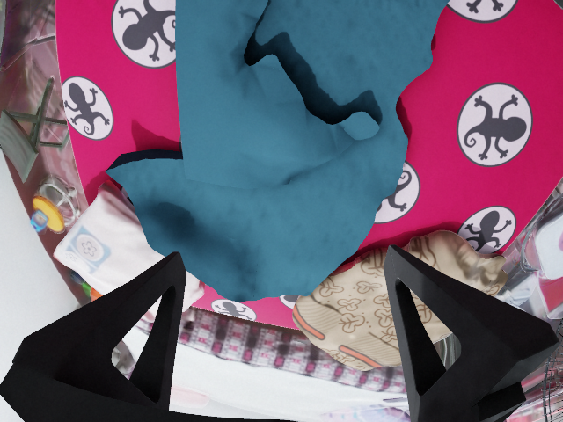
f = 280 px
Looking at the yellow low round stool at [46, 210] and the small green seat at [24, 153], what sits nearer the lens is the small green seat.
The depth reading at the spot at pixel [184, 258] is 16.3 in.
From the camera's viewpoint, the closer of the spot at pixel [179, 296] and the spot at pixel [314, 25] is the spot at pixel [179, 296].
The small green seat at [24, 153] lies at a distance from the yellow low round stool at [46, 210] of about 20.6 in.
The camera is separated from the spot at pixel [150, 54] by 11.5 in.
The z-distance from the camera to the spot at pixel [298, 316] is 21.6 in.
